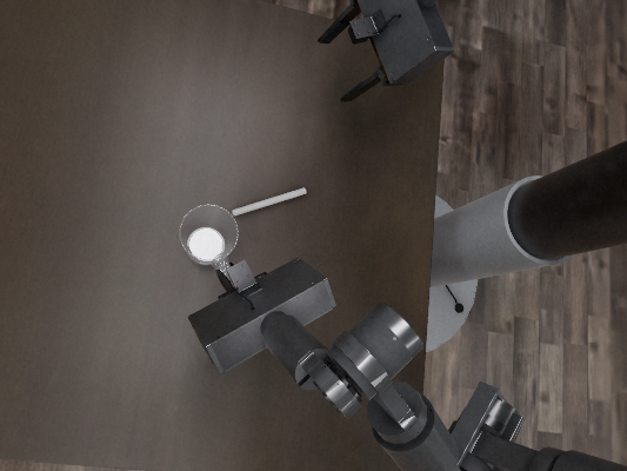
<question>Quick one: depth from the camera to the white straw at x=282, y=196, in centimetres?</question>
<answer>88.5</answer>
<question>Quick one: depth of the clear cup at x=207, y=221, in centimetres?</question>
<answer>79.5</answer>
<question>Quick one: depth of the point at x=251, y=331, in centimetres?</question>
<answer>59.4</answer>
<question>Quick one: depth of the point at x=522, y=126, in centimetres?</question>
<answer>203.3</answer>
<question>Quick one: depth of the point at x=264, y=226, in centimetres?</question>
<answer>87.7</answer>
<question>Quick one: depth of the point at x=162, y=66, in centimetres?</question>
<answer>88.3</answer>
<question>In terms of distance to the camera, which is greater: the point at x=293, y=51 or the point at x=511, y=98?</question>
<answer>point at x=511, y=98</answer>
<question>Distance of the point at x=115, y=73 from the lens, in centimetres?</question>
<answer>85.9</answer>
